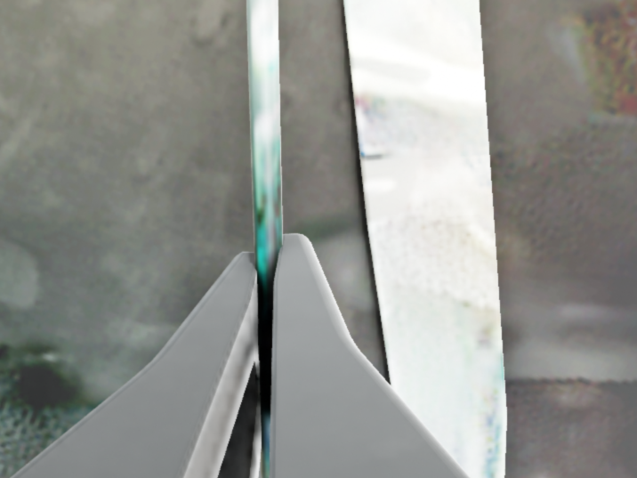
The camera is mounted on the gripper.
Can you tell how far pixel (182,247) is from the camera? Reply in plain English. The camera's distance to pixel (182,247) comes out to 16.9 cm.
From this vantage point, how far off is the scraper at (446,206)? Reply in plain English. The scraper at (446,206) is at a depth of 16.2 cm.
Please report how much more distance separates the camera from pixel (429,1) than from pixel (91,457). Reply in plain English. Along the optical axis, pixel (429,1) lies beyond pixel (91,457) by 7.4 cm.
